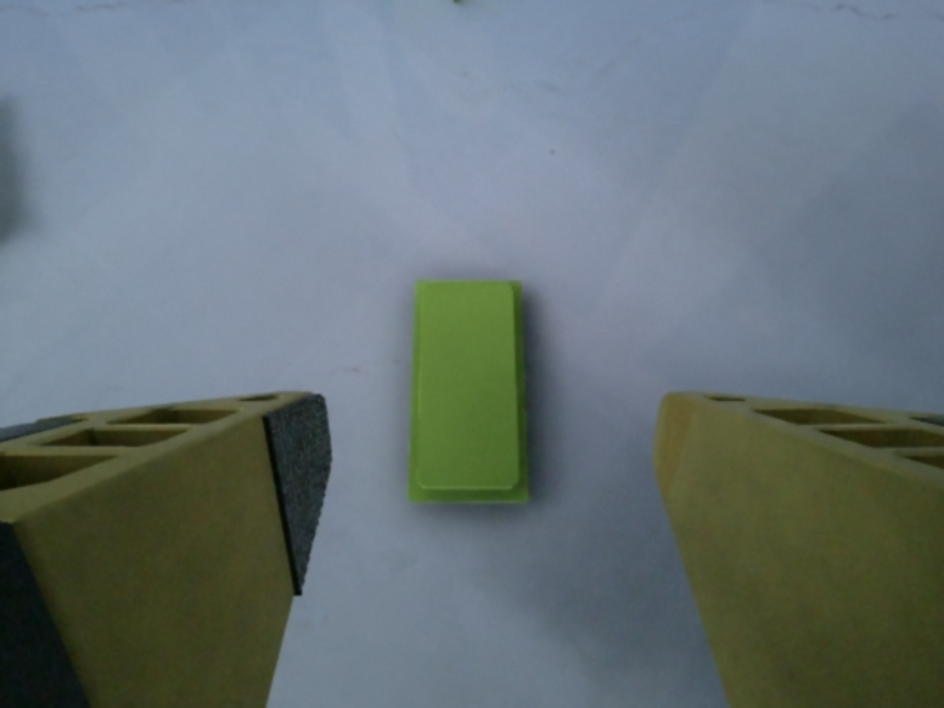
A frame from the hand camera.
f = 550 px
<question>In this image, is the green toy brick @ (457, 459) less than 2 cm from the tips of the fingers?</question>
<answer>no</answer>
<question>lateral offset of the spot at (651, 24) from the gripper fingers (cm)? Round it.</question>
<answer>right 7 cm</answer>
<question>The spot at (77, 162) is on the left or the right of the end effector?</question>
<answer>left</answer>
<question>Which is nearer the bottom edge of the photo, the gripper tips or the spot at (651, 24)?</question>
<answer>the gripper tips</answer>
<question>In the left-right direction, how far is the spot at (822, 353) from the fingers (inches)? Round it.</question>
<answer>right 4 in</answer>
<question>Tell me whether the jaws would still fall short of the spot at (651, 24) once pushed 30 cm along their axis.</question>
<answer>no</answer>
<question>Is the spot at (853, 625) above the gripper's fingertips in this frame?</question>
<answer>no</answer>
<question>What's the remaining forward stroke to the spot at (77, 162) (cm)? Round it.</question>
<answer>12 cm</answer>
